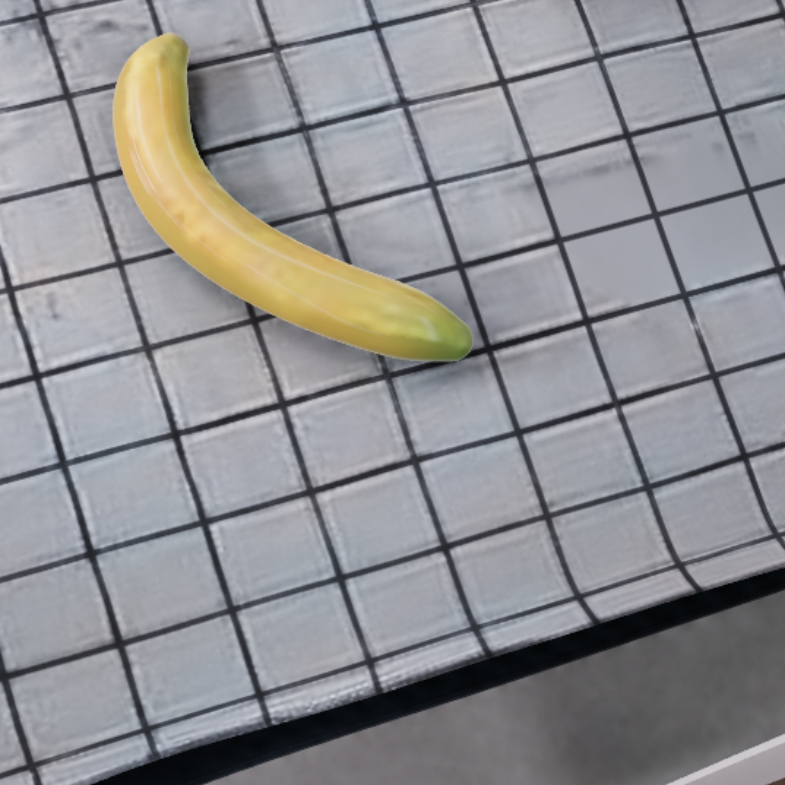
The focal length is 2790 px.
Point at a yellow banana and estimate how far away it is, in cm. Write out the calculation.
Location: (282, 271)
Edges: (117, 83), (389, 356)
Span in pixels = sqrt((389 - 117)^2 + (356 - 83)^2) = 385 px
True span: about 15.9 cm
Depth = focal length * true span / span in pixels = 2790 * 15.9 / 385 = 115.2 cm
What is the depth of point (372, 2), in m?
1.224
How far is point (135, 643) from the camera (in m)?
1.108
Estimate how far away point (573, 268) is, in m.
1.211
